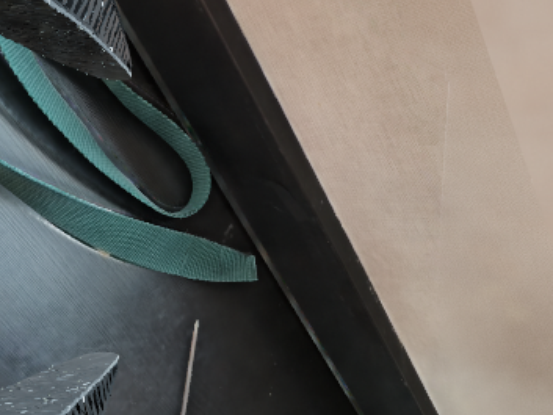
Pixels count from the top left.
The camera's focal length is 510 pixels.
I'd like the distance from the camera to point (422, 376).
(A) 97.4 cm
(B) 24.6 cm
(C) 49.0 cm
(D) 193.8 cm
(C)

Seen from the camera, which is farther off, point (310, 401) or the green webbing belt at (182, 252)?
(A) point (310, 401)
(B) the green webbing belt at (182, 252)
(A)

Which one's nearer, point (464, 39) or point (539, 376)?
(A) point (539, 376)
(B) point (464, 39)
(B)

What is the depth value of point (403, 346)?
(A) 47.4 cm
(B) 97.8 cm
(A)

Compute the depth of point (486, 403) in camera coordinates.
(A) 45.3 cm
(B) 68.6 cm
(A)

